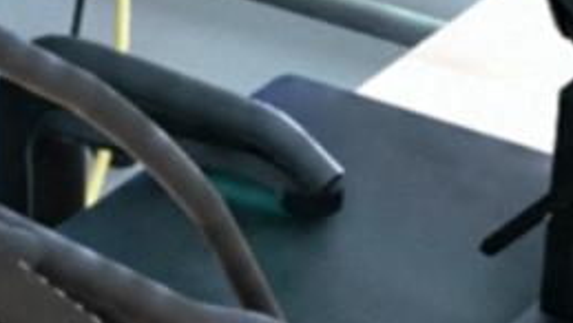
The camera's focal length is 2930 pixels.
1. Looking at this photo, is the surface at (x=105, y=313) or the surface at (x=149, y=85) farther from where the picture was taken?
The farther one is the surface at (x=149, y=85).
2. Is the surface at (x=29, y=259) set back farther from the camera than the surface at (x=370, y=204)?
no
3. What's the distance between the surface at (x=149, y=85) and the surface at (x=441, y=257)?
Looks like 0.088 m.
